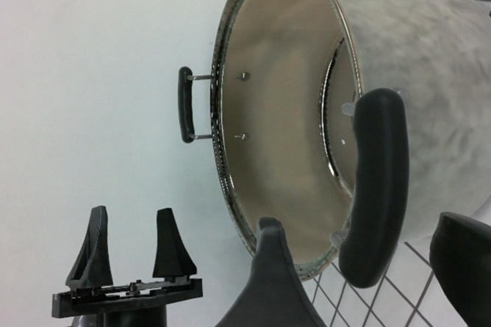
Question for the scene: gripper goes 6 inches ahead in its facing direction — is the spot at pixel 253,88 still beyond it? Yes
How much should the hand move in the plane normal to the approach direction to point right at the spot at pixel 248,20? 1.5 centimetres to the left; 6.5 centimetres up
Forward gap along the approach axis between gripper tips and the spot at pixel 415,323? 14.0 centimetres
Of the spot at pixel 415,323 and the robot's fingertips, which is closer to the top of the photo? The robot's fingertips
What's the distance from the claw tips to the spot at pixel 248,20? 24.7 centimetres
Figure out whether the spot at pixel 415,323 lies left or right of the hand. Right
